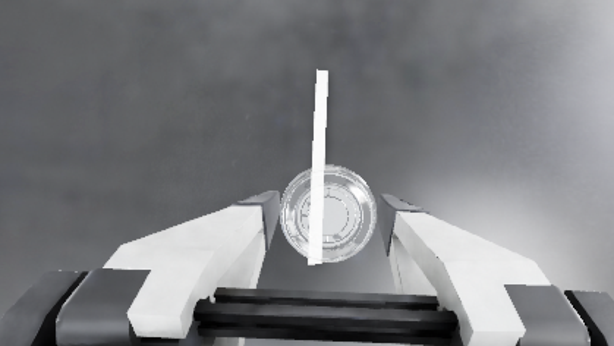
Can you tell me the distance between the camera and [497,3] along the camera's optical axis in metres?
0.29

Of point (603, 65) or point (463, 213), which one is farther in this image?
point (603, 65)

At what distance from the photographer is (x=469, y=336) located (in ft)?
0.23

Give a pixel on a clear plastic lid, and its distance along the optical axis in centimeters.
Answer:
[328,217], 16.5 centimeters

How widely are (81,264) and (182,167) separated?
3.67 inches

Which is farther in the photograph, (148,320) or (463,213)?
(463,213)

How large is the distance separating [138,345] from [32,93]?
0.936 ft

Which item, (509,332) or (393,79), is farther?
(393,79)

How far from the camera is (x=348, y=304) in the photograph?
90mm

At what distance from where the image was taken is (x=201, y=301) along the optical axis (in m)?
0.09

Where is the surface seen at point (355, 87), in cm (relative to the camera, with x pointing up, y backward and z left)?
(6.5, -27.5, -3.9)

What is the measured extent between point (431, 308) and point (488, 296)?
0.02 m

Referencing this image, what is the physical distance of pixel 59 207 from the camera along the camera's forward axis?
261 mm

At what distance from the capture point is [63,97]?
0.933 feet

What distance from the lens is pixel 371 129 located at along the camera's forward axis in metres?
0.27

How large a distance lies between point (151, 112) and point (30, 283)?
5.61 inches

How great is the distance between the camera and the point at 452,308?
0.08m

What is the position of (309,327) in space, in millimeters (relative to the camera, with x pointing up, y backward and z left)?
(-40, -89, -1)
